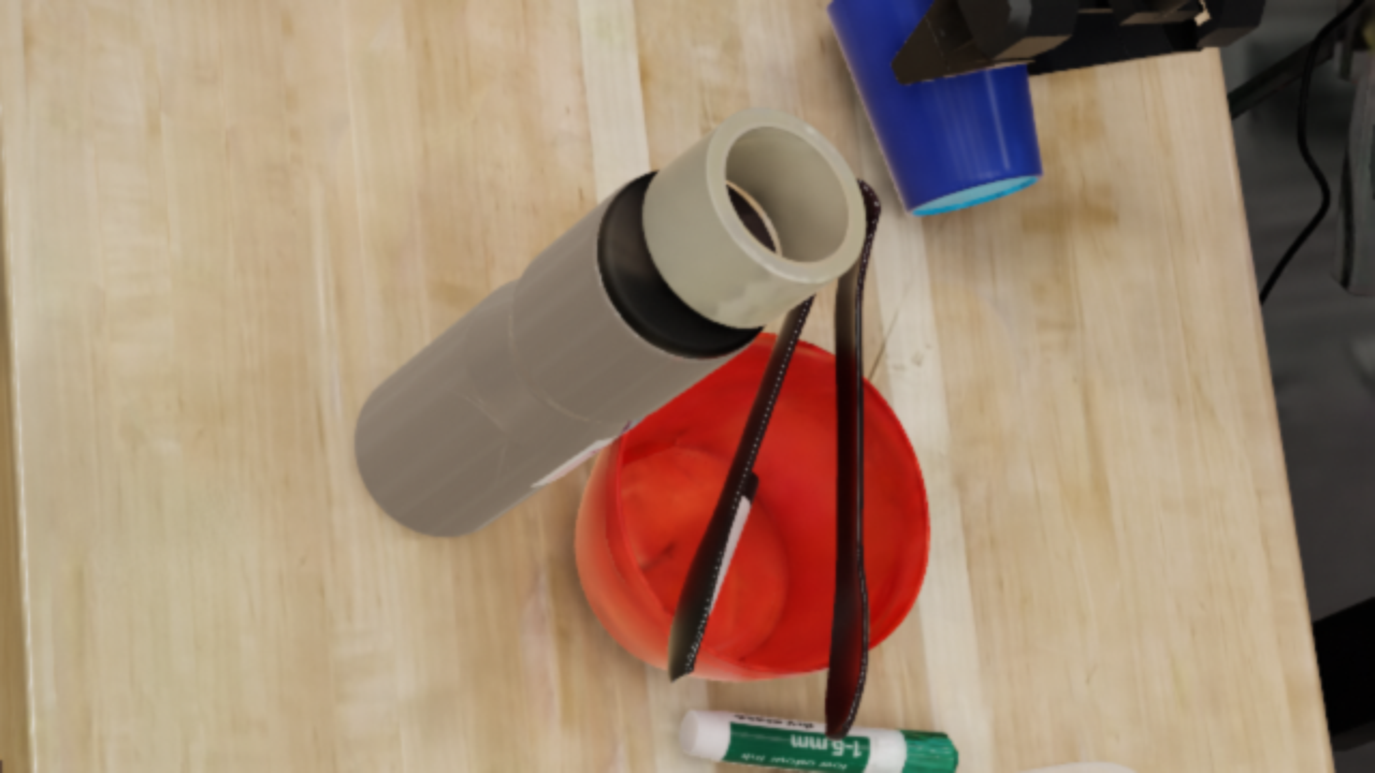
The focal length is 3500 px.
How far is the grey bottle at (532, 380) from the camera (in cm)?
128.9
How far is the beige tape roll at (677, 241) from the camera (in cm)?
121.5
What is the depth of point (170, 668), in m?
1.307
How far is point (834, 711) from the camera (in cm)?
132.3
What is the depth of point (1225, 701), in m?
1.527
